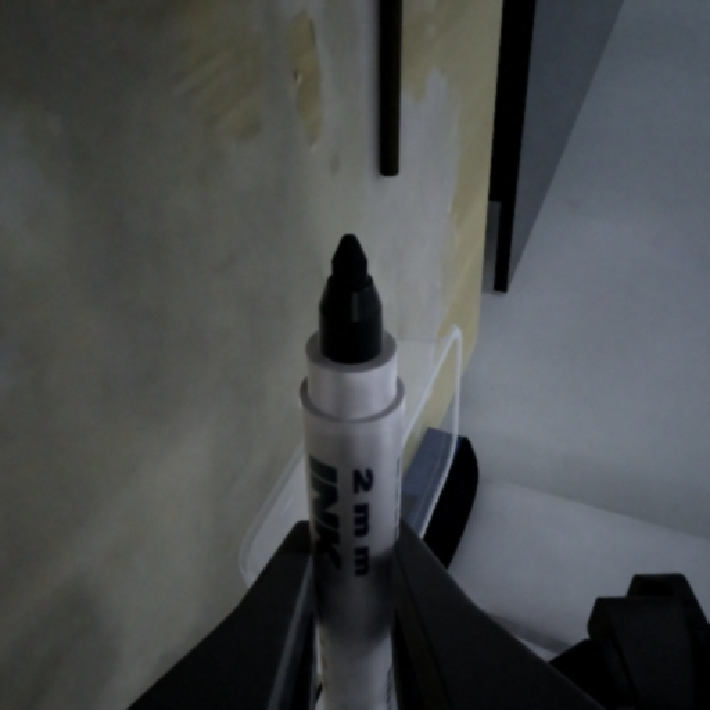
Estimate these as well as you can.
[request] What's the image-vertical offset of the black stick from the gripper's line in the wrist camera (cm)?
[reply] 5.5 cm up
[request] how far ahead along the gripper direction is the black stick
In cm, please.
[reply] 22.0 cm
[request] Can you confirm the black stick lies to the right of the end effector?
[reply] Yes
